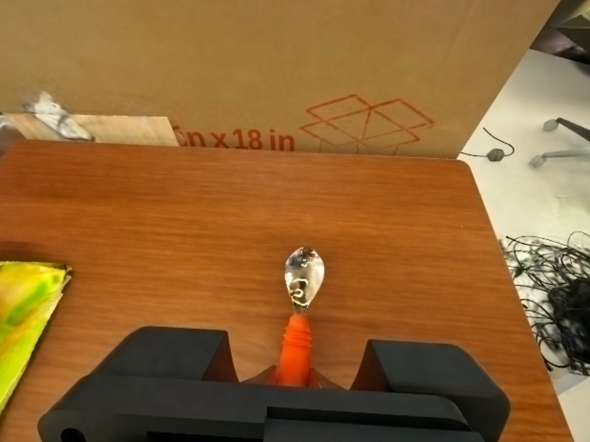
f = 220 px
depth from camera for the swivel chair at (542, 160)

Roughly 120.0 centimetres from the viewpoint.

depth from camera for the spoon at (304, 286)

Roughly 15.4 centimetres from the viewpoint.

depth from camera for the yellow folded cloth at (13, 281)

Roughly 19.0 centimetres from the viewpoint.

depth from camera for the crumpled tape at (68, 130)

Roughly 28.6 centimetres from the viewpoint.

